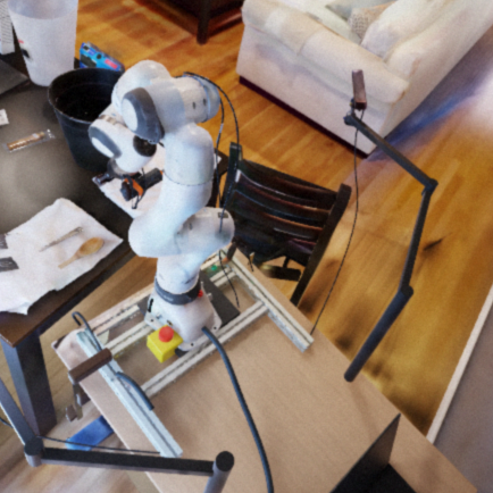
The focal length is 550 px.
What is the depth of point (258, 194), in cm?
186.5
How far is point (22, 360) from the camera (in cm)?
153.4
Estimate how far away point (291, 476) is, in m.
1.380
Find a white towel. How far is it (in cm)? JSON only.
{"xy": [41, 272], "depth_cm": 154.4}
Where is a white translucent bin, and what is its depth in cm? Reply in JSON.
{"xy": [41, 39], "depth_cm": 191.9}
